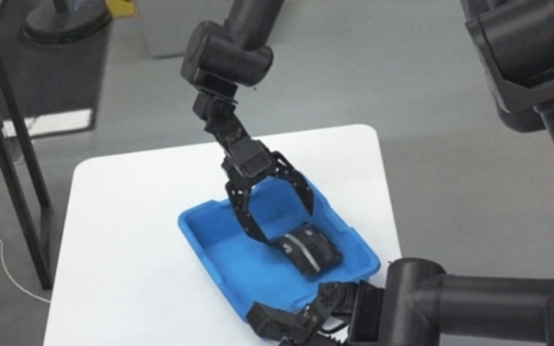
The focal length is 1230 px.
### For this image, is the camera closer to the point at (1, 163) or not, when compared with the point at (195, 91)? (Y/N)
Y

### distance from the point at (434, 179) to the point at (64, 146)? (Unit: metres)
1.17

### Judging by depth only, is the point at (143, 253) nearer to the viewer than the point at (545, 227)? (Y/N)
Y

### Depth reading at the point at (64, 146)? (Unit: metres)
3.80

